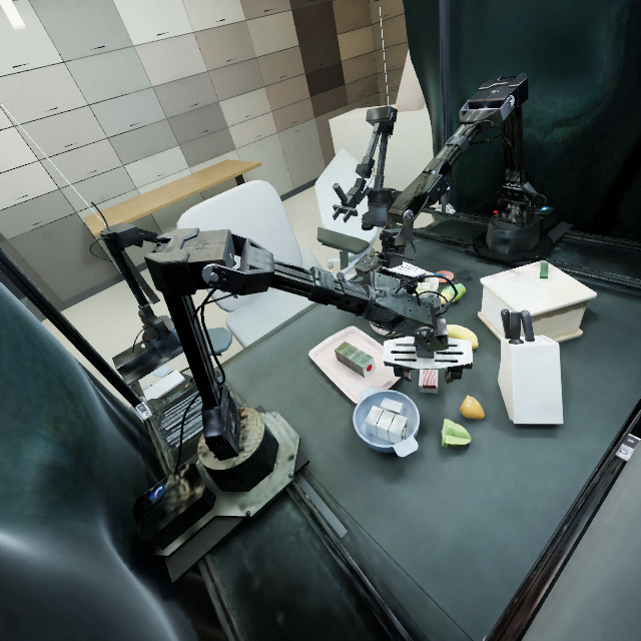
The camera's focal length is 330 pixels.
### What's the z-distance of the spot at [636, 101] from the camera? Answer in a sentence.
The camera is separated from the spot at [636, 101] by 74.8 cm.

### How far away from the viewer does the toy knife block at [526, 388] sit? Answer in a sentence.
The image puts the toy knife block at [526, 388] at a depth of 55.1 cm.

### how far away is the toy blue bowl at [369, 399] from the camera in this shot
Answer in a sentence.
The camera depth at the toy blue bowl at [369, 399] is 64.5 cm.

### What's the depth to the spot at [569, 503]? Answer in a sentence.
In camera coordinates, the spot at [569, 503] has a depth of 47.9 cm.

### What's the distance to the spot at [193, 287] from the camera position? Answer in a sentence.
The spot at [193, 287] has a depth from the camera of 35.4 cm.

